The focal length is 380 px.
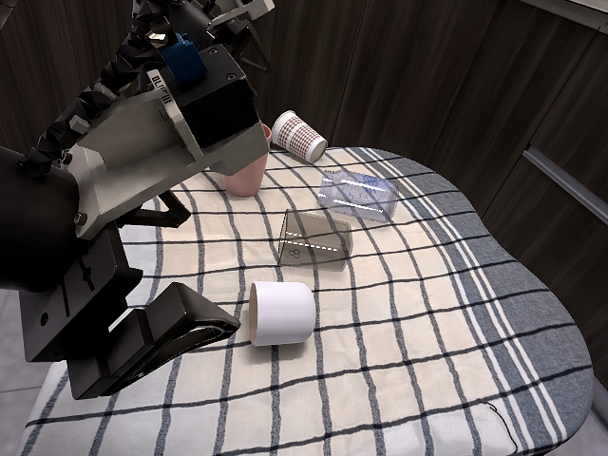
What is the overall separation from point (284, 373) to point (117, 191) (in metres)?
0.305

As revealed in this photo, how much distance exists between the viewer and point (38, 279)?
0.157 meters

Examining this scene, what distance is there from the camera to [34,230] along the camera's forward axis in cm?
14.6

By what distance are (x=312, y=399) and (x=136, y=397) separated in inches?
6.60

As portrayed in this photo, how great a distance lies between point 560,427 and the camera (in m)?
0.414

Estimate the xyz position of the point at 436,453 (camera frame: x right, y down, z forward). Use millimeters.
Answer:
(130, 221, 372)

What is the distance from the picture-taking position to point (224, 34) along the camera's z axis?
0.555 m

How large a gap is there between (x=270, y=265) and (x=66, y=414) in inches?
10.52

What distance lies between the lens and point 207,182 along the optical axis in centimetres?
63.2

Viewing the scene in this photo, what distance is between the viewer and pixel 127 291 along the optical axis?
155mm

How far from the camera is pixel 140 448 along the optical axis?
31.5 cm

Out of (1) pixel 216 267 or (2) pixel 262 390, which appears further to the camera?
(1) pixel 216 267

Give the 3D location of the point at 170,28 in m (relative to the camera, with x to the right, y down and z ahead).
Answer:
(-0.047, -0.071, 0.135)

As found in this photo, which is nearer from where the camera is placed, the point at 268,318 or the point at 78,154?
the point at 78,154

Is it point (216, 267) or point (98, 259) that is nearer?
point (98, 259)

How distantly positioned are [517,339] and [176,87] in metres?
0.515

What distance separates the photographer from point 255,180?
0.599 metres
